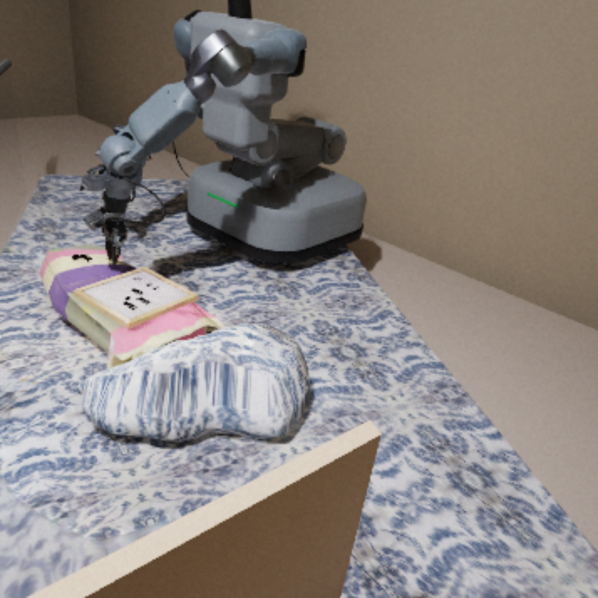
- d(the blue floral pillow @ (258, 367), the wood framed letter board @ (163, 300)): 0.4 m
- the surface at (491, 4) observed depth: 2.2 m
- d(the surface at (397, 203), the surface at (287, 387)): 1.8 m
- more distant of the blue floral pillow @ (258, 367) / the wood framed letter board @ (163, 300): The wood framed letter board
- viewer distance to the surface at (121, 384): 1.2 m
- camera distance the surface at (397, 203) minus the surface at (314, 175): 0.6 m
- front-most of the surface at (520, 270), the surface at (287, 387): The surface at (287, 387)
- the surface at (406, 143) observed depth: 2.6 m
